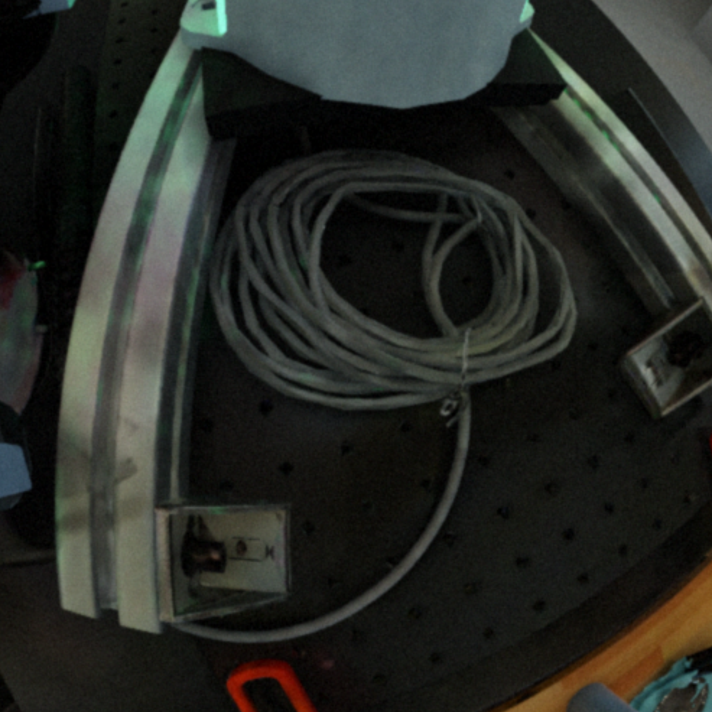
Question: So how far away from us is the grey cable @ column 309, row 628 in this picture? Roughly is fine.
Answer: roughly 15 centimetres

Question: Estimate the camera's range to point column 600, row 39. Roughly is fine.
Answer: roughly 27 centimetres

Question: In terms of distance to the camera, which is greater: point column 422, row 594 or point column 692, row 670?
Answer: point column 692, row 670

